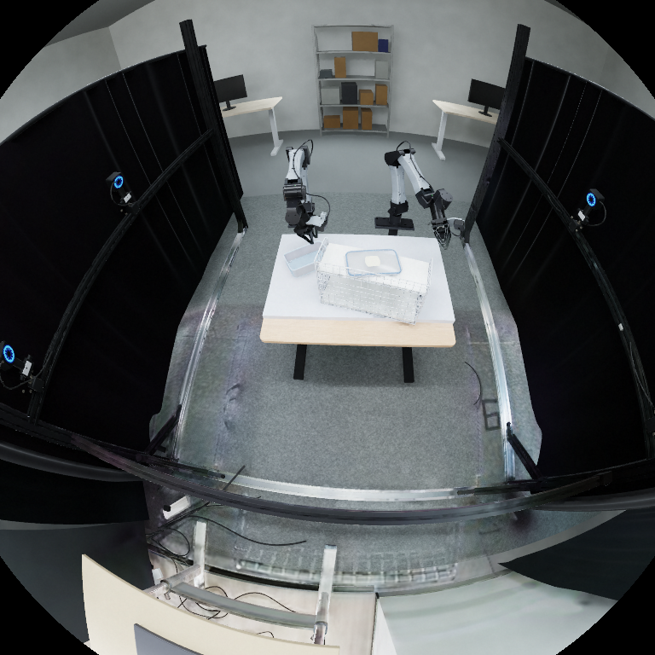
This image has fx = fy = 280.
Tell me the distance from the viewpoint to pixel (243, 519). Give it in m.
~1.2 m
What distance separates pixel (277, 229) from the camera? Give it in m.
~2.3 m
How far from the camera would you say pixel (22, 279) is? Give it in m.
~0.5 m
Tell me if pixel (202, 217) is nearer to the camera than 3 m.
Yep
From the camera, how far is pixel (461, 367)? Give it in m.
~1.6 m
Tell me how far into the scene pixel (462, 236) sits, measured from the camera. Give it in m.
~2.1 m
